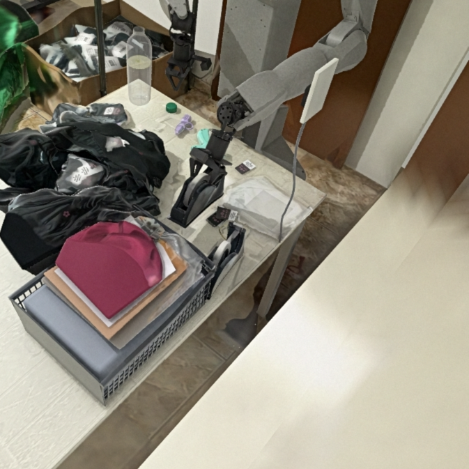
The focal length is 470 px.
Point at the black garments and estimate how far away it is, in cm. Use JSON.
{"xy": [26, 231], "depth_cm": 112.8}
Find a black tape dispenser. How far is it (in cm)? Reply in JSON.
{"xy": [182, 210], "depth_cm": 131.5}
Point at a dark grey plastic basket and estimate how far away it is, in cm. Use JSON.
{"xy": [31, 326], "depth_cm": 109.7}
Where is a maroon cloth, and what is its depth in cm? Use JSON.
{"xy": [113, 265], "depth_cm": 104.5}
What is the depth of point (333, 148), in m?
2.725
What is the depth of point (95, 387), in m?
1.026
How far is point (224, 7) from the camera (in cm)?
261.7
